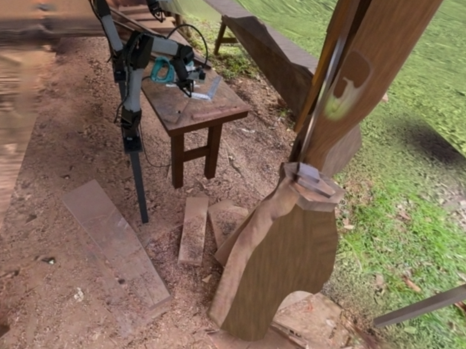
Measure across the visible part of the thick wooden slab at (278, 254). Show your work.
Physical size: about 49.2 cm
Edge pixels: (239, 235), (328, 279)
Size in the image = sqrt((328 - 239)^2 + (279 - 235)^2) = 99 px
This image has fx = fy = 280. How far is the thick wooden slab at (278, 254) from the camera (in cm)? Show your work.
Depth = focal length * physical size / size in the image = 280 * 49.2 / 99 = 139.2 cm
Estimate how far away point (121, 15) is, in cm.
216.1
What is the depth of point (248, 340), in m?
1.50
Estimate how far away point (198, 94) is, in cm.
146.4
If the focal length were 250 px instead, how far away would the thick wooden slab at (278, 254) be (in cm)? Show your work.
Depth = focal length * physical size / size in the image = 250 * 49.2 / 99 = 124.2 cm
